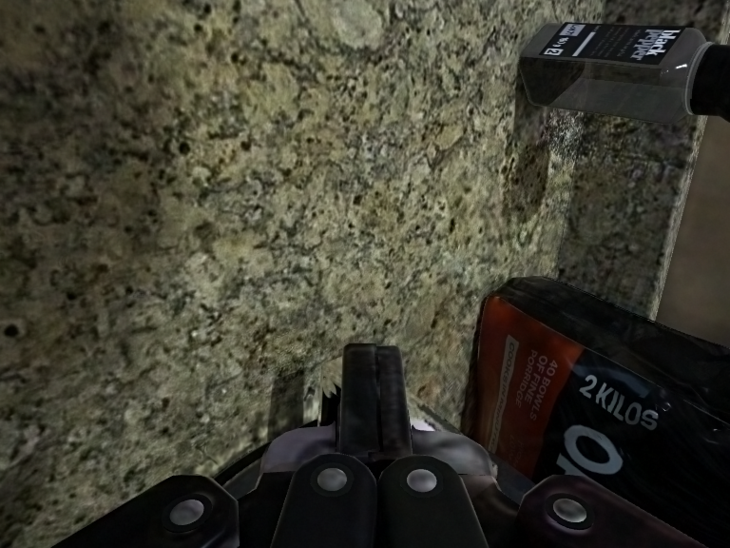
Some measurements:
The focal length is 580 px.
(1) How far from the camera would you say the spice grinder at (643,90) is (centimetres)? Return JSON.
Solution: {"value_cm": 40.9}
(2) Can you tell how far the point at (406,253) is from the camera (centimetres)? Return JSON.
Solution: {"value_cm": 45.2}
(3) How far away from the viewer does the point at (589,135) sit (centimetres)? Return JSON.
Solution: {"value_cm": 57.0}
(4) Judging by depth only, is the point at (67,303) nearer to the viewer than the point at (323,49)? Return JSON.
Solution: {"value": true}
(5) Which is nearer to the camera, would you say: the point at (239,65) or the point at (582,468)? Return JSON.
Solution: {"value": "point at (239,65)"}
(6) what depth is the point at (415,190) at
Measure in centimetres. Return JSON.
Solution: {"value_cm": 43.6}
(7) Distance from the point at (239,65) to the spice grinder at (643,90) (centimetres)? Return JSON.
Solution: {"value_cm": 28.4}
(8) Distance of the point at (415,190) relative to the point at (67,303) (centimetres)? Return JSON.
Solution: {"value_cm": 25.0}
